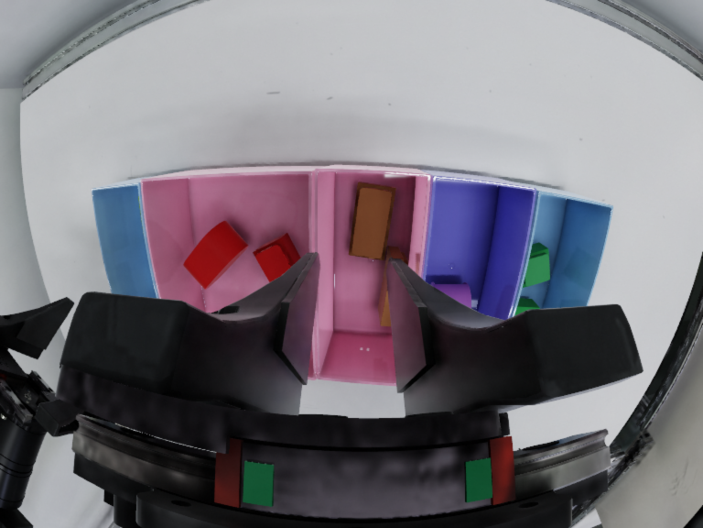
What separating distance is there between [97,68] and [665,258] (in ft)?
2.489

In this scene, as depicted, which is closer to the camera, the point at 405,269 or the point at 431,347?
the point at 431,347

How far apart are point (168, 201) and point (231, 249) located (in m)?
0.079

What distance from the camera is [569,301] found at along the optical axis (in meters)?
0.221

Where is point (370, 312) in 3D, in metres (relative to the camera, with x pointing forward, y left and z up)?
(0.295, -0.018, -0.047)

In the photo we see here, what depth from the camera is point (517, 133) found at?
0.223 metres

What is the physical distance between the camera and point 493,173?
9.40 inches

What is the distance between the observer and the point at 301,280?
10.5cm

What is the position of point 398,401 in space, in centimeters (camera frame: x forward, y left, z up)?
(34.0, -5.7, -16.8)

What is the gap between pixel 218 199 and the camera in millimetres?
270

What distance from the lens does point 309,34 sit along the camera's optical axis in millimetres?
211

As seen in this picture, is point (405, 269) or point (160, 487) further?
point (405, 269)

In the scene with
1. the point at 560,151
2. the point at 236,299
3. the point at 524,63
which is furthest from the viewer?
the point at 236,299

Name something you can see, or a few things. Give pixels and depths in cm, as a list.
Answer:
- light blue container (111, 213): 23.6 cm
- red toy brick (220, 244): 24.3 cm
- brown toy brick (363, 228): 25.1 cm

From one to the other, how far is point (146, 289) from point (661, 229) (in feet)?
2.048

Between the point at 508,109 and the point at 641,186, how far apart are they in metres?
0.186

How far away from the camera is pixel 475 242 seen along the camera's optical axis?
0.257 m

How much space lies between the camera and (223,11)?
205mm
